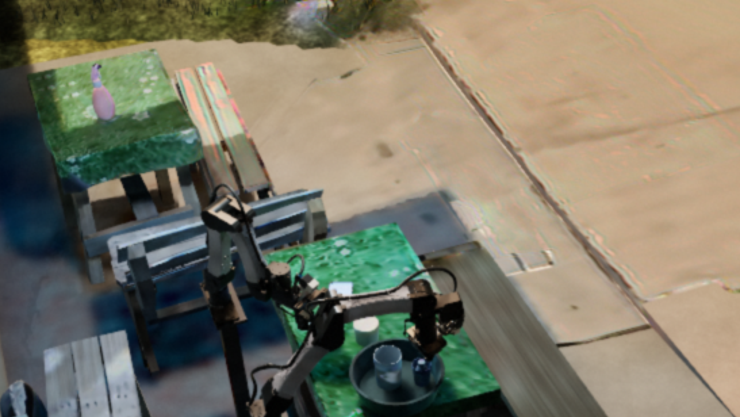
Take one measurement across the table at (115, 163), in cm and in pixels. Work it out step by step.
Real size ≈ 55.1 cm
Opposite edges: (57, 180), (202, 140)
Size in the image = √((202 − 57)² + (180 − 140)²) = 150 px
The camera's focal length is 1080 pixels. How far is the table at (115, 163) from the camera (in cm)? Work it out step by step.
Depth = focal length × real size ÷ size in the image = 1080 × 55.1 ÷ 150 = 396.7 cm
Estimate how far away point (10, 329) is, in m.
4.166
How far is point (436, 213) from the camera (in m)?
4.648
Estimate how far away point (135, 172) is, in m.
4.017
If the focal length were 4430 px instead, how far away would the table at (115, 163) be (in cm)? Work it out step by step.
Depth = focal length × real size ÷ size in the image = 4430 × 55.1 ÷ 150 = 1627.3 cm
